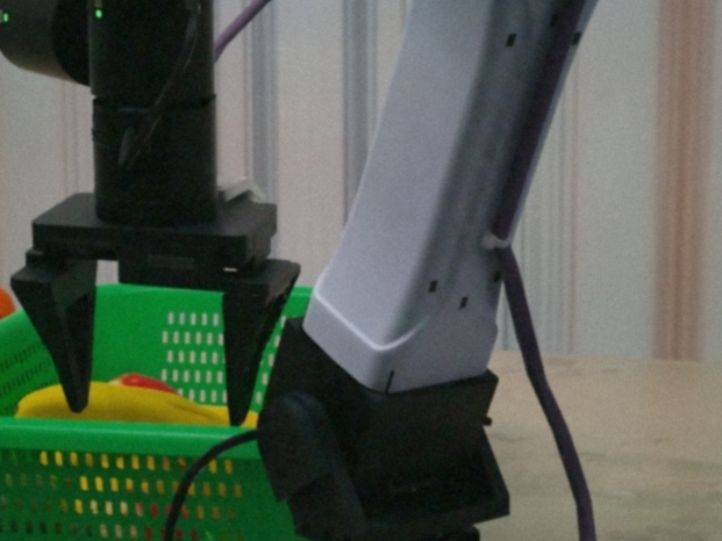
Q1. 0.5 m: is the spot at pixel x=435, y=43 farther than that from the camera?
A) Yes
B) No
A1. A) Yes

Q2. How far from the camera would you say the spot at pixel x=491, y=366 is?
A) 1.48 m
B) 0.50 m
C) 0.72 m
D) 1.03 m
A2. A) 1.48 m

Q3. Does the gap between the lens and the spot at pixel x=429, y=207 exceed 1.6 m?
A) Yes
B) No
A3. B) No

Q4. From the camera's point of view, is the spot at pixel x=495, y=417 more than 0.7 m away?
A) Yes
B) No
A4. A) Yes

